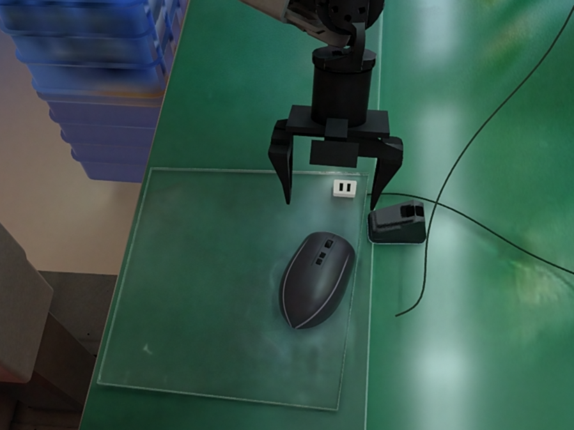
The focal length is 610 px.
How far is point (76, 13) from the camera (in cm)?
123.4
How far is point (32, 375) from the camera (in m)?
1.017
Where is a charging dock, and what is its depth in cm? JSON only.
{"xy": [387, 220], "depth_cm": 73.2}
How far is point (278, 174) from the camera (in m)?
0.641
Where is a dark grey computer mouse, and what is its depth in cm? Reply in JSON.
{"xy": [325, 253], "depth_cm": 70.0}
